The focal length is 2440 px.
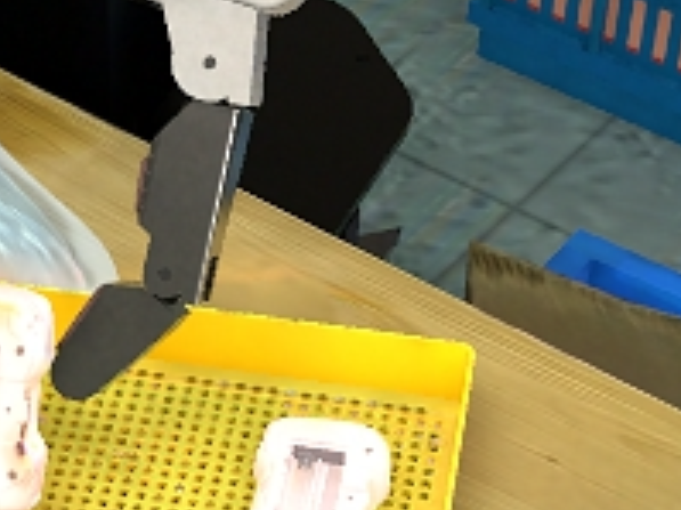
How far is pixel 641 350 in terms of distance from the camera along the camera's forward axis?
4.434 ft

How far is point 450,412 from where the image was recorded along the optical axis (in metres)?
1.029

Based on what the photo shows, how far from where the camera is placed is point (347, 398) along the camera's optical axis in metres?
1.032

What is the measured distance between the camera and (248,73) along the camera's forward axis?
912 millimetres

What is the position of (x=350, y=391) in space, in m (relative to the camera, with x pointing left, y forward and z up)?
(-0.004, 1.036, -0.058)

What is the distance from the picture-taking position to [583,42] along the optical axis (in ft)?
8.117

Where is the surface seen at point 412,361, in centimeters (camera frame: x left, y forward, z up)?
(-3.0, 102.5, -4.5)

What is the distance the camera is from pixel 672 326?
1320mm

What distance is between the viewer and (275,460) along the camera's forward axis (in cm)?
98.0

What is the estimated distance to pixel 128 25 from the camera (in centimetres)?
191.8

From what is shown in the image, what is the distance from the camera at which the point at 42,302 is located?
3.021ft

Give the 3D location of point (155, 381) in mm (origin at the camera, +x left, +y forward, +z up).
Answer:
(78, 1034, -54)
